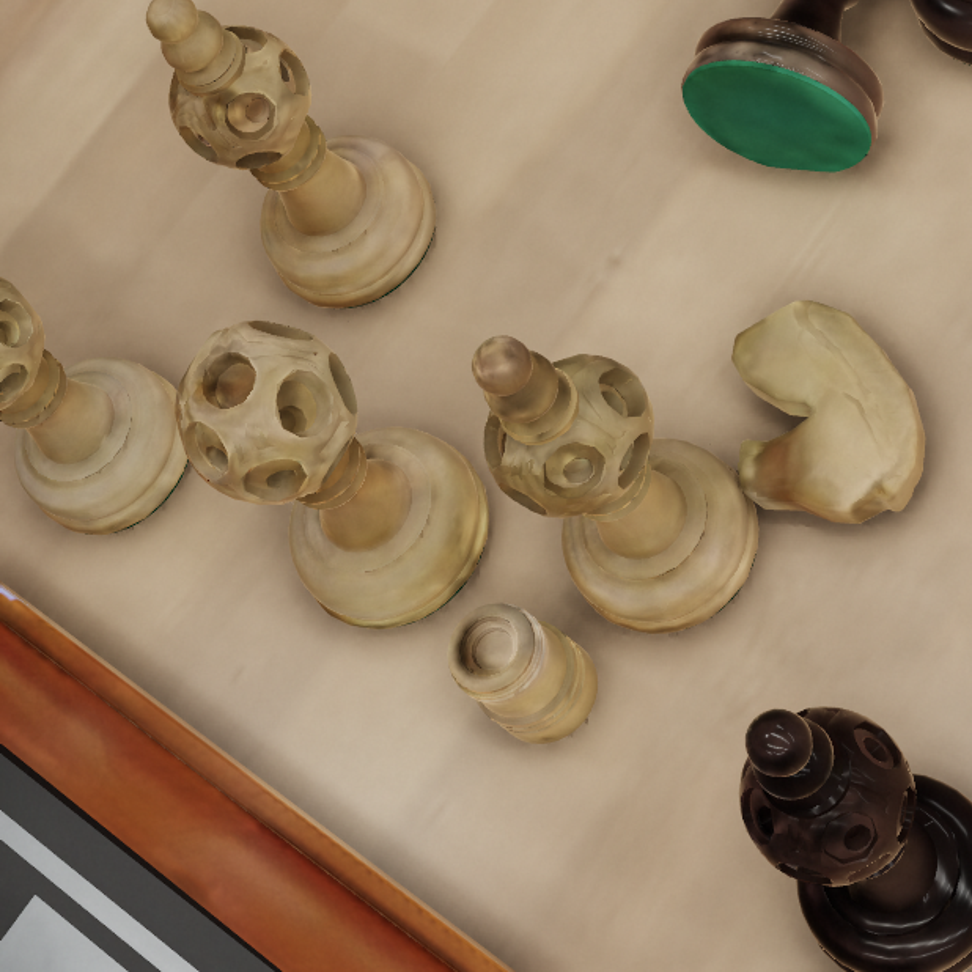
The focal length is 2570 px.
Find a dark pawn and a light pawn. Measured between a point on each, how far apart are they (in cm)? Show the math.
Dark pawn: pixel (815, 774), depth ≈ 29.3 cm
Light pawn: pixel (640, 546), depth ≈ 36.5 cm
Difference across the image ≈ 2.8 cm
Depth difference = 36.5 - 29.3 = 7.2 cm
Distance = sqrt(difference across the image^2 + depth difference^2) = sqrt(2.8^2 + 7.2^2) = 7.7 cm
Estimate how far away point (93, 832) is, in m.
0.37
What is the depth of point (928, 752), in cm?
35.3
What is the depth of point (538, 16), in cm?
43.1
